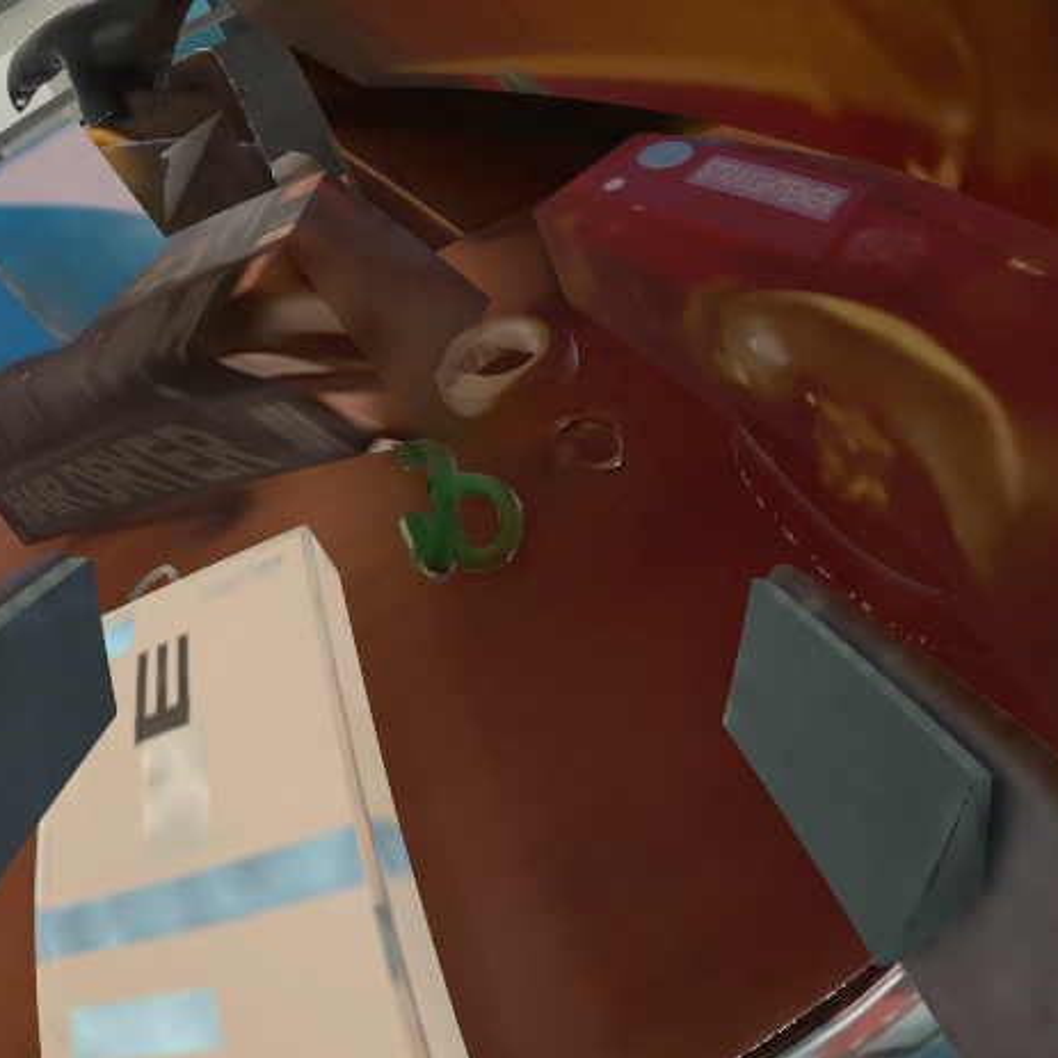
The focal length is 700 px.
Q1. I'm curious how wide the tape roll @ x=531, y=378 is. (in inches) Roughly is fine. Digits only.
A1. 2

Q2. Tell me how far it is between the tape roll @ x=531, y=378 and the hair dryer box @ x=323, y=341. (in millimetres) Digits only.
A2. 71

